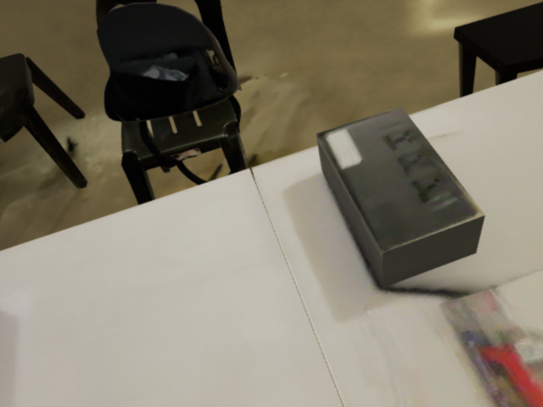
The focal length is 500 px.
[request] Depth to the black plastic chair at (184, 141), please. Give it in feet.
[reply] 5.0 ft.
[request] Depth to the point at (167, 159), please. Give it in feet.
[reply] 5.0 ft.
[request] Depth to the black backpack at (182, 53), please. Give it in feet.
[reply] 5.1 ft.
